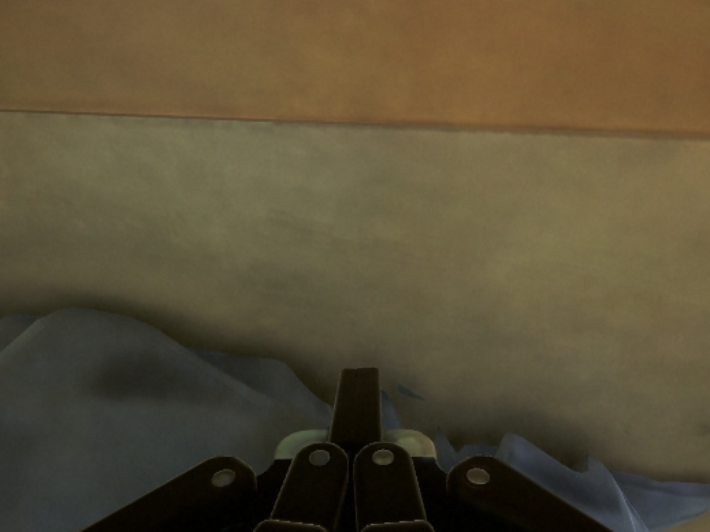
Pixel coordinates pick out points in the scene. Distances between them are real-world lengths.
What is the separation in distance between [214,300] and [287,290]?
2.5 cm

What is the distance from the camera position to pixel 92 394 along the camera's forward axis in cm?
15.2

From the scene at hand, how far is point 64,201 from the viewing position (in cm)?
15.7

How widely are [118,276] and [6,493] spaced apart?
0.208ft

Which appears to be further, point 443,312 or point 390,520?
point 443,312

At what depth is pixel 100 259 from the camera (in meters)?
0.165

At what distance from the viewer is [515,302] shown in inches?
6.03

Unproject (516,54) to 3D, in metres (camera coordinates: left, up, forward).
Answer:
(-0.039, 0.051, 0.122)

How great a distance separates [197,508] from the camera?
9.6 cm

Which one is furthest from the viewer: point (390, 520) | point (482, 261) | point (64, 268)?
point (64, 268)

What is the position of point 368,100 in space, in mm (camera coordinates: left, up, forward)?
(-4, 42, 132)

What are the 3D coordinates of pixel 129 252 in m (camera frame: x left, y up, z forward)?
(0.069, 0.004, 0.163)

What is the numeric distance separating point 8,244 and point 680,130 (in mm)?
194

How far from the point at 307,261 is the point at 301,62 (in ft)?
0.184

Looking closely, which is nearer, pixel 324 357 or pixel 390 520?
pixel 390 520

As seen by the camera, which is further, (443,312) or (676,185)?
(443,312)

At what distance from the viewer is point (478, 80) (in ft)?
0.414

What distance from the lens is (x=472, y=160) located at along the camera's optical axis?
135 mm

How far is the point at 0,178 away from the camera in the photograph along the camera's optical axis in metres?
0.157

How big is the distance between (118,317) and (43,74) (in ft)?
0.237

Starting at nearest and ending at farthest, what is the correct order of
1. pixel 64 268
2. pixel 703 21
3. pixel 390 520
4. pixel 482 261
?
1. pixel 390 520
2. pixel 703 21
3. pixel 482 261
4. pixel 64 268

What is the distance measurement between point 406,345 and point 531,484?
72mm

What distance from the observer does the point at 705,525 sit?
18.5 centimetres
